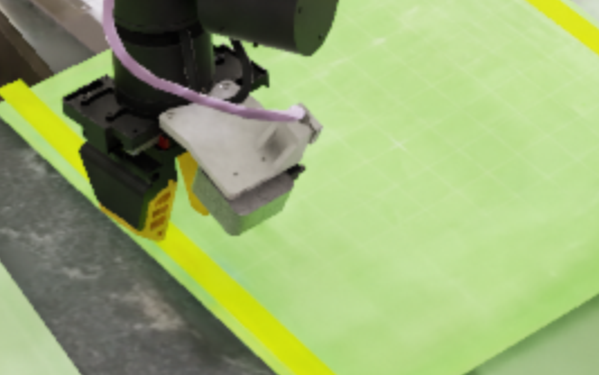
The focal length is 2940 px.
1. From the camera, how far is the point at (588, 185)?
1.78 meters.
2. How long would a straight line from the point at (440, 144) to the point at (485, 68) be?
0.08 meters.
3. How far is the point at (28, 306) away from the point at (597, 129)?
0.38 meters.
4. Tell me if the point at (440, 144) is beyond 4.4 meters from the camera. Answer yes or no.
No.
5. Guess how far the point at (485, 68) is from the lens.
1.85 meters.
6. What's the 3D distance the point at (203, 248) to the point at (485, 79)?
0.24 meters.
